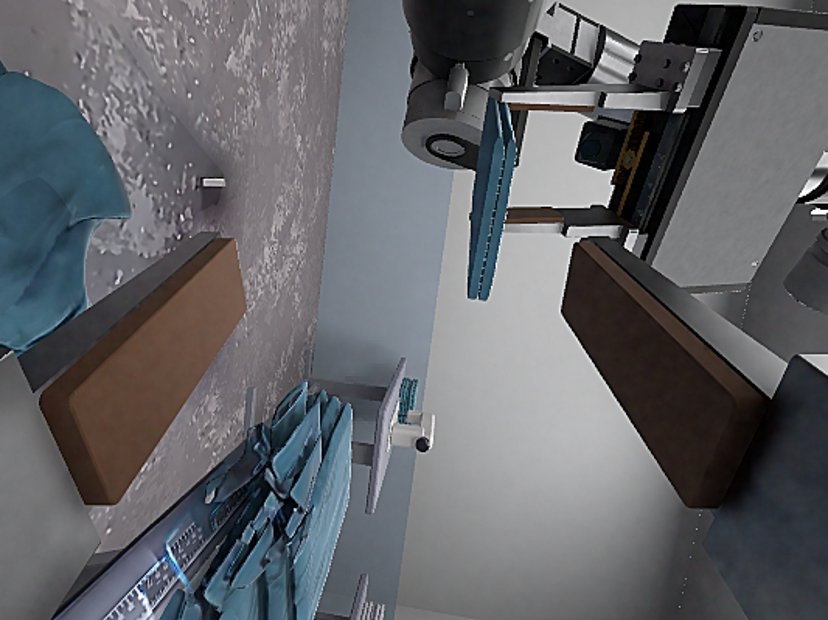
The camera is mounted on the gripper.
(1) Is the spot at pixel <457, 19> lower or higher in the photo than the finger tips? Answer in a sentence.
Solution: The spot at pixel <457, 19> is higher in the photo.
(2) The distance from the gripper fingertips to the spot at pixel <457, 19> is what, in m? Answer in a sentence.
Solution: The spot at pixel <457, 19> is located 0.32 meters from the end effector's fingertips.
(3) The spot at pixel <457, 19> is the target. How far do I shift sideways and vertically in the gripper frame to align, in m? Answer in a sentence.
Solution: The alignment correction needed for the spot at pixel <457, 19> in the gripper frame is 0.04 meters to the right and 0.07 meters up.
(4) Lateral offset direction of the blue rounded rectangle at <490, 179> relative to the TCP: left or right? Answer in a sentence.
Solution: Relative to my fingers, the blue rounded rectangle at <490, 179> is on my right.
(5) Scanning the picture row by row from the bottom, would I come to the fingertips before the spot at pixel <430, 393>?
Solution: No.
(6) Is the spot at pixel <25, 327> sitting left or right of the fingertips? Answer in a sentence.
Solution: The spot at pixel <25, 327> lies to the gripper's left.
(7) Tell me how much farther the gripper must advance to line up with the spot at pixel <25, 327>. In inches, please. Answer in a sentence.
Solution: Looking down the gripper's axis, the fingertips are behind the spot at pixel <25, 327> by 4 inches.
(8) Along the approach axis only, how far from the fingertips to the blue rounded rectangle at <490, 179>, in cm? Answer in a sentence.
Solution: Projected onto the approach axis, the distance from the fingertips to the blue rounded rectangle at <490, 179> comes to 6 centimeters.
